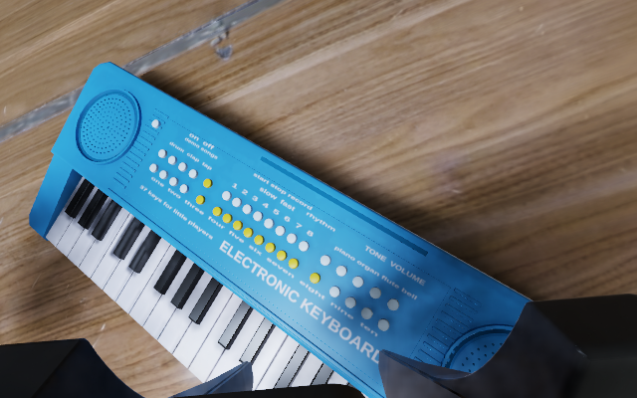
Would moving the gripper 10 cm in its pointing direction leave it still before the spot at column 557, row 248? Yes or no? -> no
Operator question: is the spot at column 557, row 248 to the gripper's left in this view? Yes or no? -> no
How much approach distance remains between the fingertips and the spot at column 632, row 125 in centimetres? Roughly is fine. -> ~10 cm
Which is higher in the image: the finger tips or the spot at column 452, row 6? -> the spot at column 452, row 6
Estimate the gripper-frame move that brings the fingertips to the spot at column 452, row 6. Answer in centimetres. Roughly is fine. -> 12 cm right / 17 cm up / 19 cm forward
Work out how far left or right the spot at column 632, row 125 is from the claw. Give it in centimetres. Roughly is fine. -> 22 cm right
